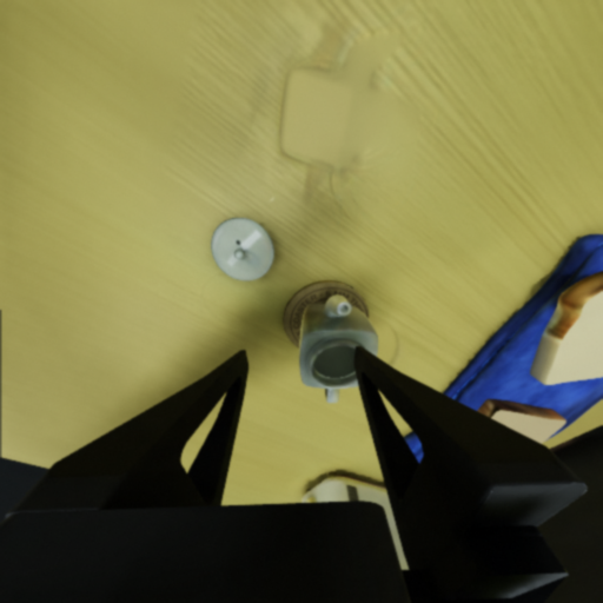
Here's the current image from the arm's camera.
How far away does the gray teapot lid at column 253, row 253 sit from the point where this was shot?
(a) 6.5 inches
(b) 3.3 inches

(a)

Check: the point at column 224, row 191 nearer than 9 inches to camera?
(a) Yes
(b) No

(a)

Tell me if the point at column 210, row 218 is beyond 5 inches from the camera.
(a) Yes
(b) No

(a)

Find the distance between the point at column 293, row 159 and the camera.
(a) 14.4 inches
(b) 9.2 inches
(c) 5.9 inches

(c)

